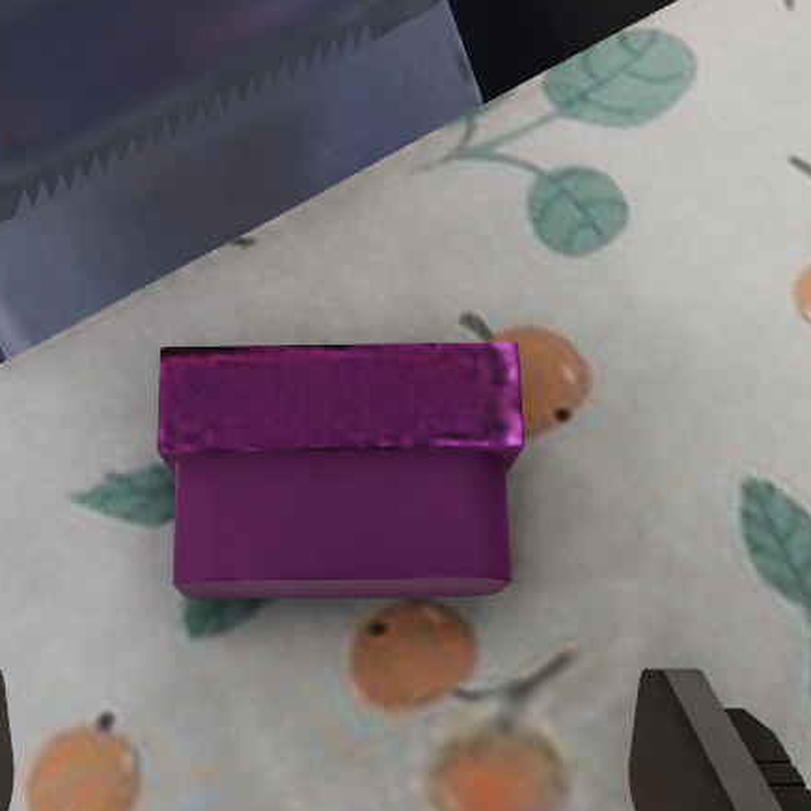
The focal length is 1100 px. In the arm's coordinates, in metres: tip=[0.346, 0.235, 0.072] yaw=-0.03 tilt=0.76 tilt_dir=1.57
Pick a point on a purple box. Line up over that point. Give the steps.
Purple box: at (370, 521)
Where the gripper would land: (324, 734)
Gap right in the picture ~ 0.008 m
Gap up in the picture ~ 0.032 m
Picture right, in the arm's axes = (cos(yaw), sin(yaw)) = (cos(-0.03), sin(-0.03)) = (1.000, -0.030)
Picture up, in the arm's axes = (-sin(yaw), cos(yaw)) = (0.030, 1.000)
Move = gap right * picture right + gap up * picture up = 0.008 * (1.000, -0.030) + 0.032 * (0.030, 1.000) = (0.009, 0.032) m
Target = tip + move = (0.346, 0.235) + (0.009, 0.032) = (0.355, 0.267) m
Distance to move = sqrt(0.009**2 + 0.032**2) = 0.033 m
Lined up before the move (within 0.02 m)? 0.033 >= 0.02, so no
